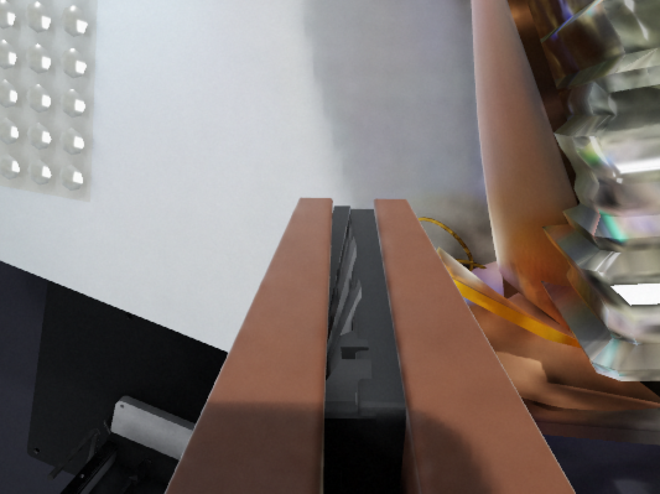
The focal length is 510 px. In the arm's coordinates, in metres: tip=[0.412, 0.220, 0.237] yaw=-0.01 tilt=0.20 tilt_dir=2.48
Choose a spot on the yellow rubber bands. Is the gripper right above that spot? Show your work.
Yellow rubber bands: pixel (474, 264)
Going straight down, the gripper lands at: (404, 142)
Gap right in the image ≈ 0.037 m
Gap up in the image ≈ -0.055 m
Image right, in the arm's axes = (cos(yaw), sin(yaw)) = (cos(-0.01), sin(-0.01)) = (1.000, -0.010)
Image up, in the arm's axes = (-sin(yaw), cos(yaw)) = (0.010, 1.000)
Move = gap right · image right + gap up · image up = 0.037 · (1.000, -0.010) + (-0.055) · (0.010, 1.000) = (0.036, -0.055) m
Goal = tip + move = (0.412, 0.220) + (0.036, -0.055) = (0.448, 0.165) m
Distance to move = √(0.036² + (-0.055)²) = 0.066 m
Lined up (within 0.02 m)? 0.066 ≥ 0.02, so no
